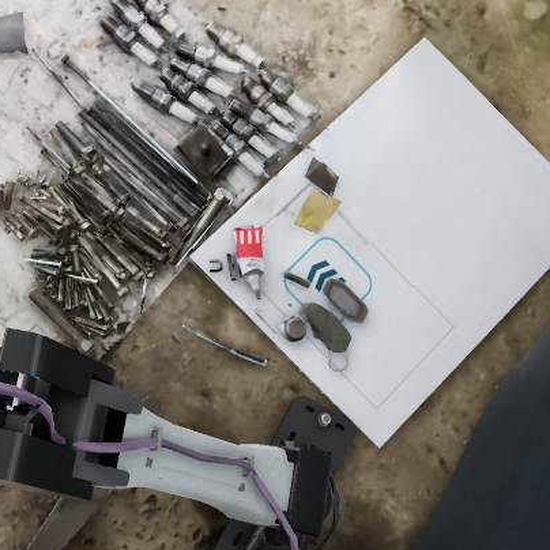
How wide must the gripper open to fit around the dark square block? Give it in mm. Format: JSON
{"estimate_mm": 49}

Checking: how far is the yellow square @ (317, 214) from the white printed sheet @ (433, 275)? Give it in mm. Format: JSON
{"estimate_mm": 137}

